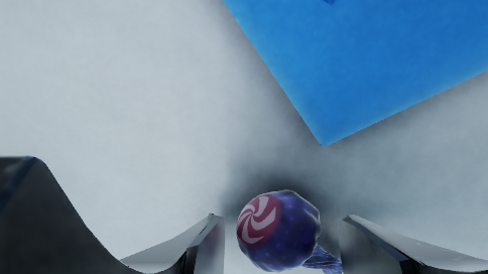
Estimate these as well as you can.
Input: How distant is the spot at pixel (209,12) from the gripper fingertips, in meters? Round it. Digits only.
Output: 0.07
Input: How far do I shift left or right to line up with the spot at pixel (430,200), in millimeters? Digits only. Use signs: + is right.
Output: 53
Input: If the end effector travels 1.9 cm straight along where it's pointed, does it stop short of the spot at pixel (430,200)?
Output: no
